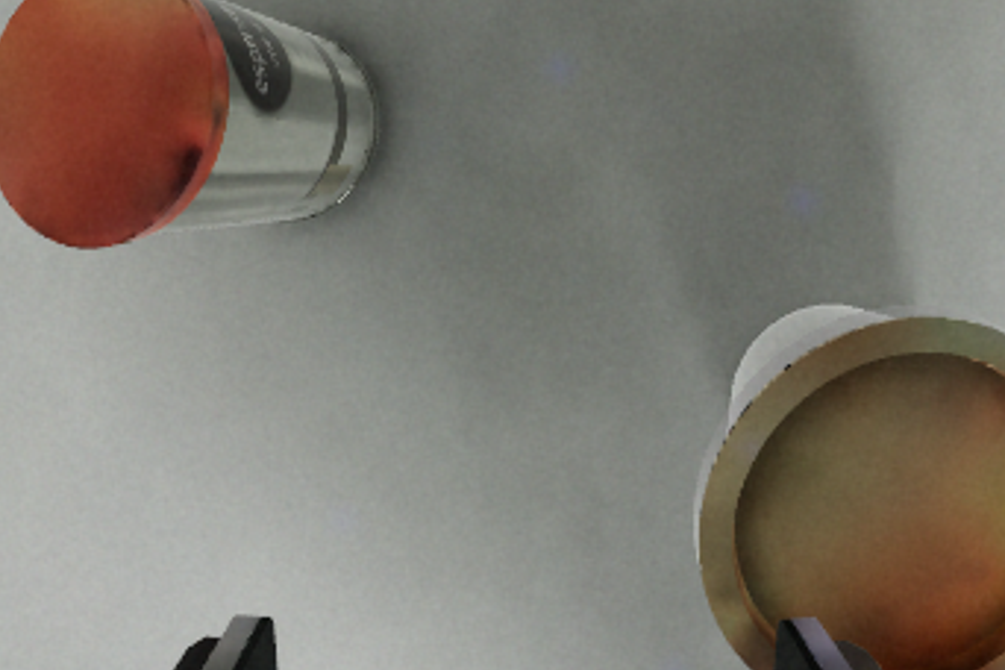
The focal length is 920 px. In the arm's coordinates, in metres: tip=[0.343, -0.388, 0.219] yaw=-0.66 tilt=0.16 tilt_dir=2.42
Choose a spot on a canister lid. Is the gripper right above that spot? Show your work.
Canister lid: pixel (113, 166)
Spot straight below the gripper: (608, 408)
Offset right in the image ≈ -0.115 m
Offset up in the image ≈ 0.089 m
Image right, in the arm's axes = (cos(yaw), sin(yaw)) = (cos(-0.66), sin(-0.66)) = (0.790, -0.613)
Image up, in the arm's axes = (-sin(yaw), cos(yaw)) = (0.613, 0.790)
Move = offset right * image right + offset up * image up = -0.115 * (0.790, -0.613) + 0.089 * (0.613, 0.790) = (-0.036, 0.141) m
Goal = tip + move = (0.343, -0.388) + (-0.036, 0.141) = (0.307, -0.247) m
Distance to move = sqrt((-0.036)^2 + 0.141^2) = 0.146 m
Lined up (within 0.02 m)? 0.146 >= 0.02, so no
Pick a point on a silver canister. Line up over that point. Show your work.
Silver canister: pixel (327, 121)
Spot straight below the gripper: (608, 408)
Offset right in the image ≈ -0.088 m
Offset up in the image ≈ 0.103 m
Image right, in the arm's axes = (cos(yaw), sin(yaw)) = (cos(-0.66), sin(-0.66)) = (0.790, -0.613)
Image up, in the arm's axes = (-sin(yaw), cos(yaw)) = (0.613, 0.790)
Move = offset right * image right + offset up * image up = -0.088 * (0.790, -0.613) + 0.103 * (0.613, 0.790) = (-0.006, 0.135) m
Goal = tip + move = (0.343, -0.388) + (-0.006, 0.135) = (0.337, -0.253) m
Distance to move = sqrt((-0.006)^2 + 0.135^2) = 0.135 m
Already lined up (within 0.02 m)? 0.135 >= 0.02, so no
